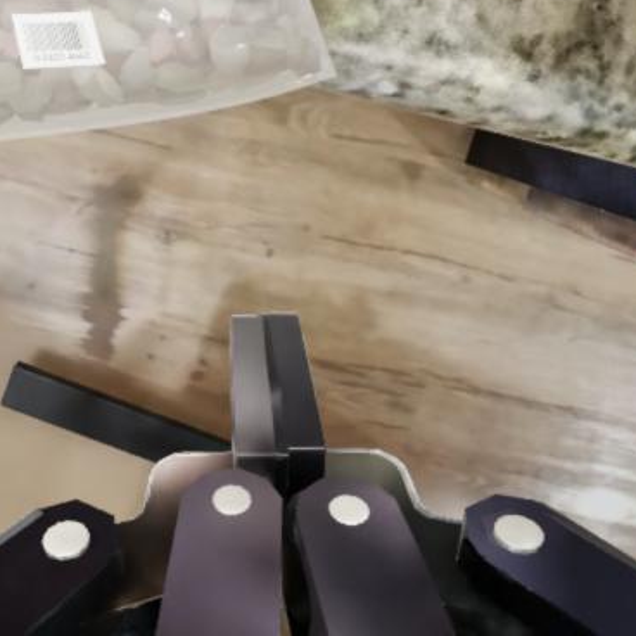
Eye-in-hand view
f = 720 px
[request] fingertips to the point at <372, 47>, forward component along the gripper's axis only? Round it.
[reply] 7 inches
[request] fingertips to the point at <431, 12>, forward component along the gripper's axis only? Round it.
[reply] 7 inches
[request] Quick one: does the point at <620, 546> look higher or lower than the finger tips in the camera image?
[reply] lower
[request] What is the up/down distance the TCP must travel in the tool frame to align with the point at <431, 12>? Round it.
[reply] 1 inch up
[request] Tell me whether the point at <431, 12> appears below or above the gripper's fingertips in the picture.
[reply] above
